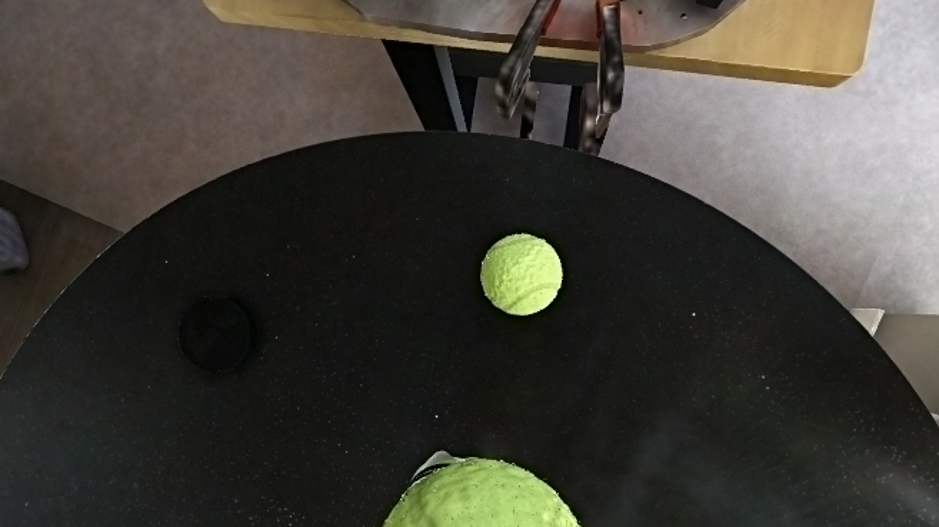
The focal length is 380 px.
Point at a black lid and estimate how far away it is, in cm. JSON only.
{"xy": [207, 333], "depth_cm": 38.0}
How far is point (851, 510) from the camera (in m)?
0.335
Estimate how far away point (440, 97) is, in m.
0.625
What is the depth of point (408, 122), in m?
1.143
